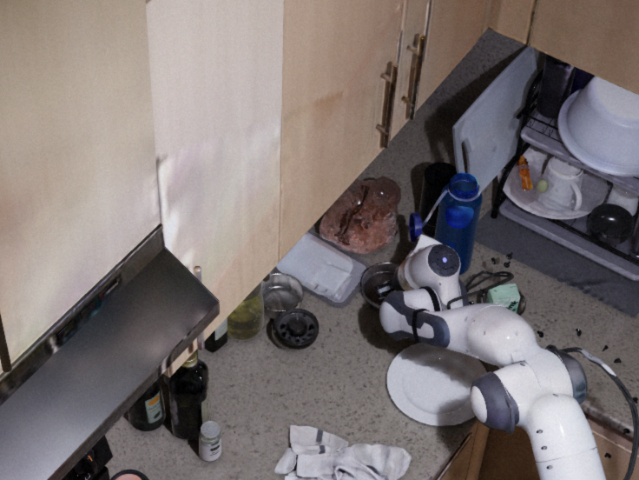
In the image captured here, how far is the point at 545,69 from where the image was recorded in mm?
3060

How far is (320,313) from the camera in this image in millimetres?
3105

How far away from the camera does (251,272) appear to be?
234.5cm

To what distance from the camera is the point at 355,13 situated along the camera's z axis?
2.228 m

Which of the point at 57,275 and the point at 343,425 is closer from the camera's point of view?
the point at 57,275

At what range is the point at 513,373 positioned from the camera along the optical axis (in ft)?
8.092

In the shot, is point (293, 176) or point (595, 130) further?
point (595, 130)

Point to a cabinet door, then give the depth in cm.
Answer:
(318, 94), 224.7 cm

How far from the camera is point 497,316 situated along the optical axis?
8.342 ft

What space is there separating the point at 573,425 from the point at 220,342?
920mm

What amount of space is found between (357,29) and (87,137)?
0.700 metres

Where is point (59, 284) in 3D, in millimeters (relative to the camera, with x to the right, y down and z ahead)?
(-342, 59, 1809)

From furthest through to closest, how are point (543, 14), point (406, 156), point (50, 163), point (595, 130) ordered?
point (406, 156)
point (595, 130)
point (543, 14)
point (50, 163)

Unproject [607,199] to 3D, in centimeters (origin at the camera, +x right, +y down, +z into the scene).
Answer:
(69.6, -9.8, 332.1)

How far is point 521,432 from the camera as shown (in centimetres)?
322.2

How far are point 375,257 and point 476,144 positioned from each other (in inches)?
14.27

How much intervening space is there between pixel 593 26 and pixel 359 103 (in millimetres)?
582

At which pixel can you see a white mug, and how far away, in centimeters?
(565, 176), 316.1 centimeters

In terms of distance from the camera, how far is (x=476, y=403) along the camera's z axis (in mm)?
2466

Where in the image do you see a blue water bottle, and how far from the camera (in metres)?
(459, 201), 3.010 metres
